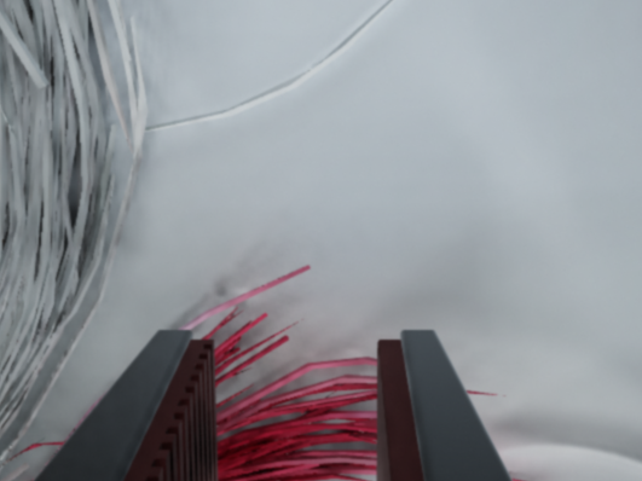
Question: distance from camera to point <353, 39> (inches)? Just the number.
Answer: 7.8

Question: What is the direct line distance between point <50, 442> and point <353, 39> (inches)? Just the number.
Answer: 4.6

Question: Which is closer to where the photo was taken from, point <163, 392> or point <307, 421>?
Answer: point <163, 392>

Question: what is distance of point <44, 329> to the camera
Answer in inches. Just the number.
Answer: 9.2

